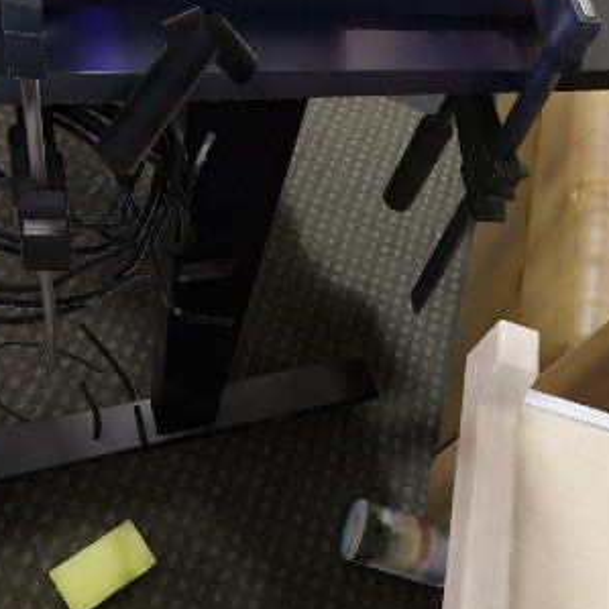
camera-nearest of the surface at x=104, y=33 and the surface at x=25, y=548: The surface at x=104, y=33.
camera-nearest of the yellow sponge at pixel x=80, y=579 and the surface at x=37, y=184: The surface at x=37, y=184.
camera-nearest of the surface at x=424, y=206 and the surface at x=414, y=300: The surface at x=414, y=300.
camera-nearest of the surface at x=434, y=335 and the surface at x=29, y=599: The surface at x=29, y=599.
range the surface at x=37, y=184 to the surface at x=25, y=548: 0.709 m.
